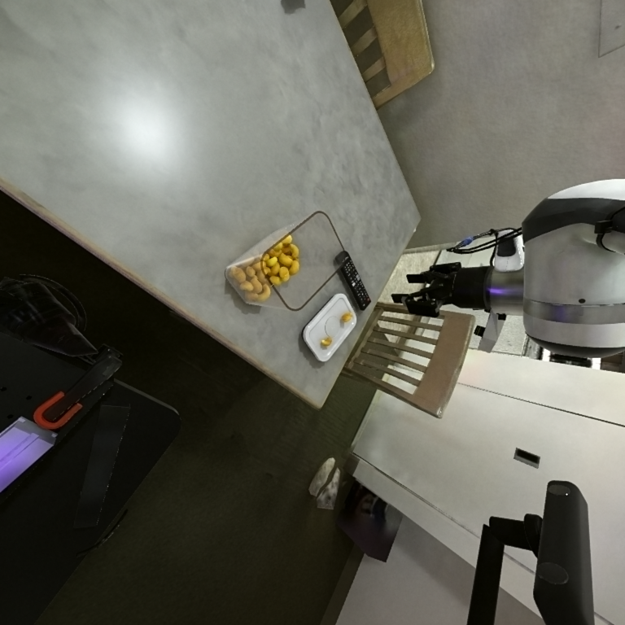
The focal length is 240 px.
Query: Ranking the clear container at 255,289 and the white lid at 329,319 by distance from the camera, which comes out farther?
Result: Of the two, the clear container at 255,289 and the white lid at 329,319, the farther is the white lid.
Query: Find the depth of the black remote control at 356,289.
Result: The camera depth at the black remote control at 356,289 is 645 millimeters.
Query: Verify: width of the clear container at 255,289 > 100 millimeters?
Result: yes
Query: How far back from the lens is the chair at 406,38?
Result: The chair at 406,38 is at a depth of 589 millimeters.
